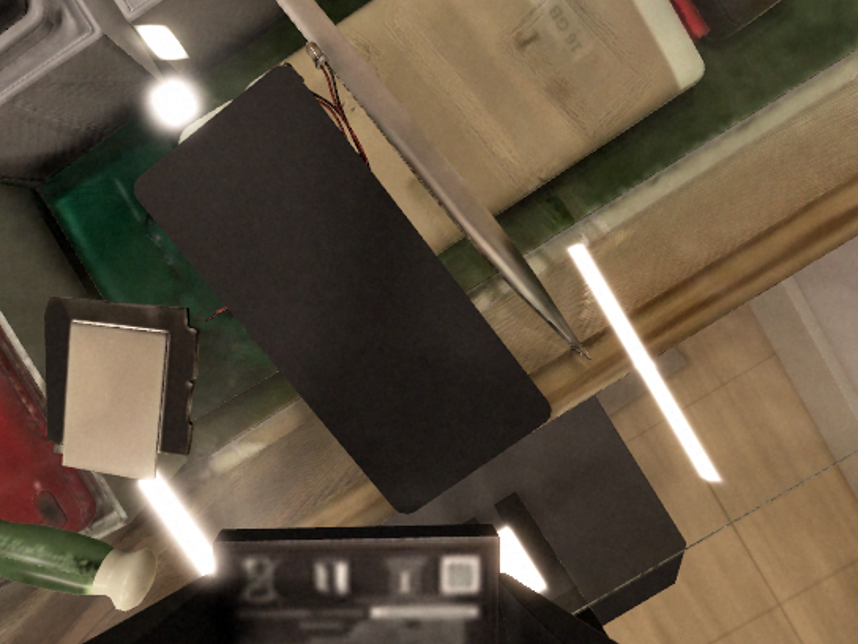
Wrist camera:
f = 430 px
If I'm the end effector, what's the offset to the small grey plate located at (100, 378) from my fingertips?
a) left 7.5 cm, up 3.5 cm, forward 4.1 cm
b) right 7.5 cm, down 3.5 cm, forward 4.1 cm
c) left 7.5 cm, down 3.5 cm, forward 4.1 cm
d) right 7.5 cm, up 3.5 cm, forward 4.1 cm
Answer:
a)
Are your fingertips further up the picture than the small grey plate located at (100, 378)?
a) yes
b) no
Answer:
b)
